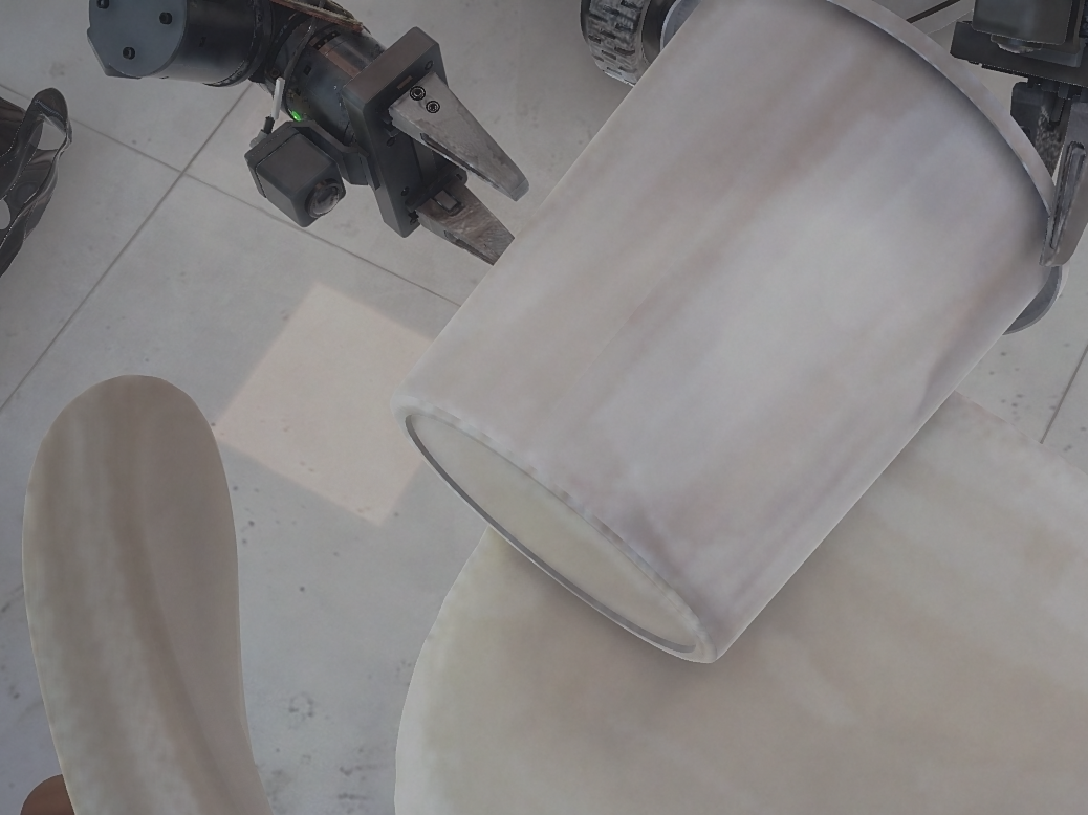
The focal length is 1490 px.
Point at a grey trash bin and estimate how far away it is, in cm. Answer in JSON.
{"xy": [821, 280], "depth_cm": 59.8}
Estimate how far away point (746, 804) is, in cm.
70.2
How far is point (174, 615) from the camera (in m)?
0.412
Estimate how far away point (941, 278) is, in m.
0.623
